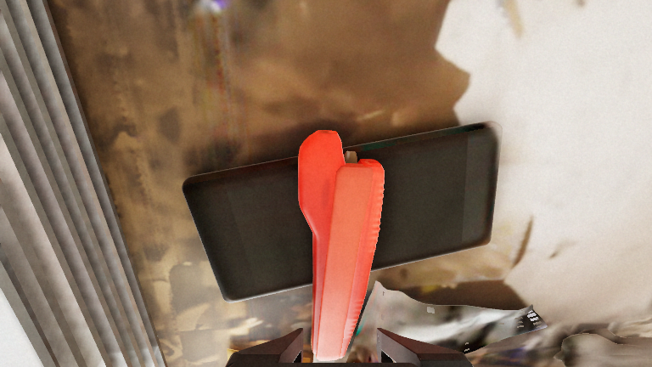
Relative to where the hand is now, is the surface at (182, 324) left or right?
Left.
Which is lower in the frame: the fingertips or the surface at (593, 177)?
The fingertips.
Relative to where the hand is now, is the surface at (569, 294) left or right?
Right.
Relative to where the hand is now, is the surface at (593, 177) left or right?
Right.
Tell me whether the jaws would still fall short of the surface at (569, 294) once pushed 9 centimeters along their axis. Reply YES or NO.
NO.
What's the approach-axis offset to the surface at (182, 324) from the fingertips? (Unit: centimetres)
1.0 centimeters.
